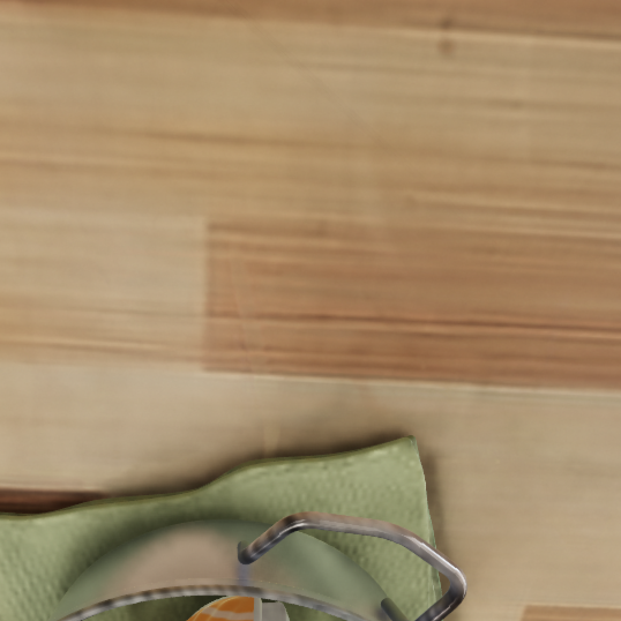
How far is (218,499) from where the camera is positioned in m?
0.09

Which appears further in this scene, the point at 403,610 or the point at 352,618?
the point at 403,610

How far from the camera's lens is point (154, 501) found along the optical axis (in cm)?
8.5

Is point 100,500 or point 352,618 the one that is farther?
point 100,500

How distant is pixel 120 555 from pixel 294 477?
4.0 centimetres

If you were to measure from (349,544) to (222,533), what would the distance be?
31mm

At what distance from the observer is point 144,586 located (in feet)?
0.19

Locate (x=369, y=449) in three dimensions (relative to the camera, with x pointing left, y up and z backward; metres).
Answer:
(-0.013, -0.033, -0.089)

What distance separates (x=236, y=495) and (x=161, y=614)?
3.8 centimetres

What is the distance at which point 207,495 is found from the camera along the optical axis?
85 millimetres

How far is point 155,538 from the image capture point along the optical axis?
7.8 cm

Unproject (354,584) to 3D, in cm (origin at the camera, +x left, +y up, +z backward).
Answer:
(-0.9, -5.7, -7.7)

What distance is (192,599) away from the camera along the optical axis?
8.7 cm

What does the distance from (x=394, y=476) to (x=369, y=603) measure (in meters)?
0.03

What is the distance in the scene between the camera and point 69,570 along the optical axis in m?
0.08

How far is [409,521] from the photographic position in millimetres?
91
